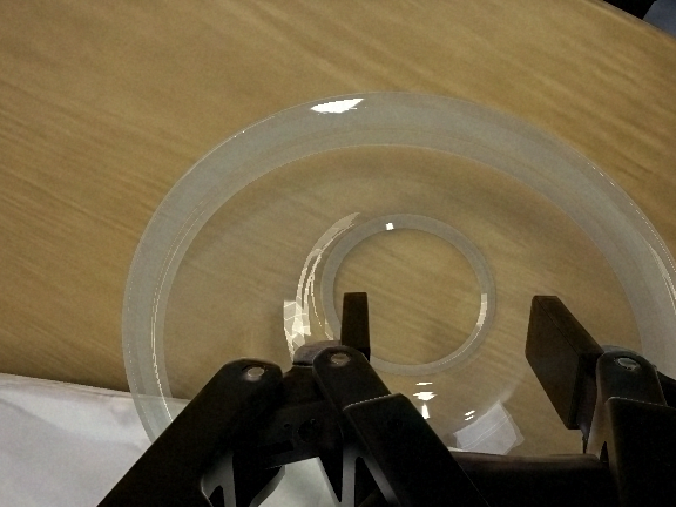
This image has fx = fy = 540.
Tell which is farther away: pixel (358,417) or pixel (99,439). -> Pixel (99,439)
Pixel (664,488) or pixel (501,49): which one is nearer the camera? -> Pixel (664,488)
camera to pixel (343,407) distance pls
[centimeters] Roughly is fine. -> 10 cm
Taking pixel (516,501) as the closer one, how much farther is pixel (193,151) (centimeters)? Roughly is fine. -> 15 cm
